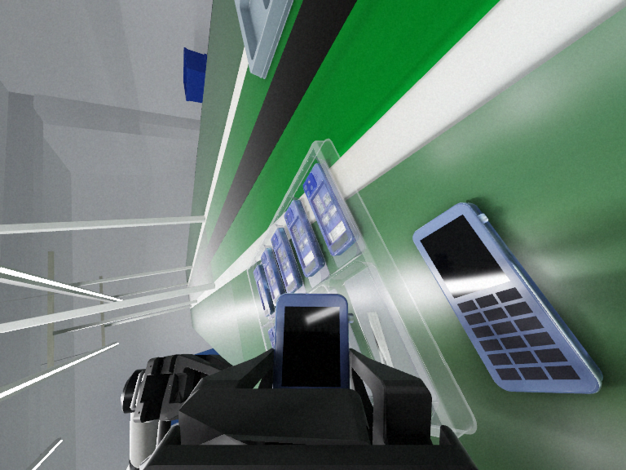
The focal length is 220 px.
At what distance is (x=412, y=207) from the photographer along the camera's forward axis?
218 mm

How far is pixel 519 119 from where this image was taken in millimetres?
147

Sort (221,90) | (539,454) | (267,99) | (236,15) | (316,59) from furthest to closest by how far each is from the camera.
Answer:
(221,90), (236,15), (267,99), (316,59), (539,454)

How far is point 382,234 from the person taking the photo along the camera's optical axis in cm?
25.1

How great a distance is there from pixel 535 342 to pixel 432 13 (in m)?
0.26

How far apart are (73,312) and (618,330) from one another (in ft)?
5.35

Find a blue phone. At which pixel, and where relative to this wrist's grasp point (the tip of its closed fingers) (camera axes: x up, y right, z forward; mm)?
(497, 290), offset (53, 128, -15)

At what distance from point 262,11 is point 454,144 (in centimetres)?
49.1

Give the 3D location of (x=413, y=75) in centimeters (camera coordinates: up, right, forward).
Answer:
(14.5, 9.2, 20.5)

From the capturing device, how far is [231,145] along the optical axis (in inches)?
30.06

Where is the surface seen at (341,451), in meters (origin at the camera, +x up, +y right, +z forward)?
(-0.067, 0.009, 0.069)

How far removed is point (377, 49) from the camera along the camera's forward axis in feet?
0.77

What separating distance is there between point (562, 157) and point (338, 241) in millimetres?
204

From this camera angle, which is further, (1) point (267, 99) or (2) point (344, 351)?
(1) point (267, 99)

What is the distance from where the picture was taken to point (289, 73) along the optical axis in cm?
38.9

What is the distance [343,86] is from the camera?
282 mm

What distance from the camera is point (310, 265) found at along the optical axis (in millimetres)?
361

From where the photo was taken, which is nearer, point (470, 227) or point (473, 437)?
point (470, 227)
